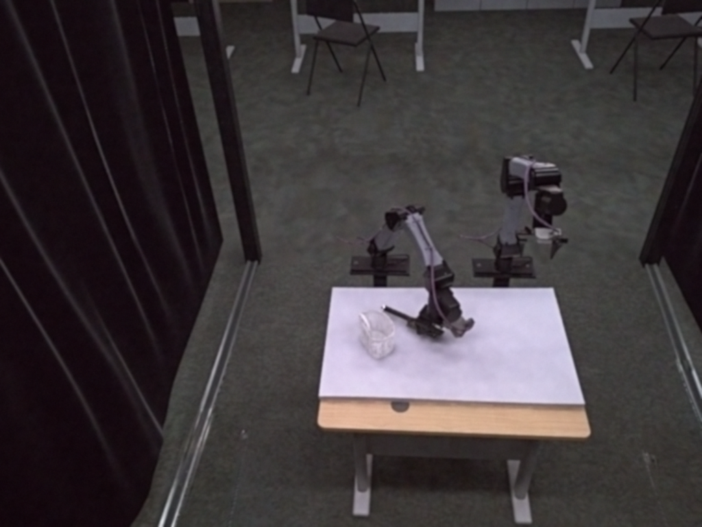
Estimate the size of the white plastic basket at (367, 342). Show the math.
Actual span ~ 15.6 cm
Edge pixels: (375, 310), (379, 357)
Span in pixels = sqrt((379 - 375)**2 + (357 - 310)**2) = 47 px
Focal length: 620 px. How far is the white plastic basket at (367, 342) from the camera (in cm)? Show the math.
Depth = focal length * actual span / span in pixels = 620 * 15.6 / 47 = 205.8 cm
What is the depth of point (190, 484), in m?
2.389
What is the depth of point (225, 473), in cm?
242.0
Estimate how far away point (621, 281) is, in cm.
314.6
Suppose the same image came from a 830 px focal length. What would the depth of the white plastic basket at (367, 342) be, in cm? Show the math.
Depth = focal length * actual span / span in pixels = 830 * 15.6 / 47 = 275.5 cm
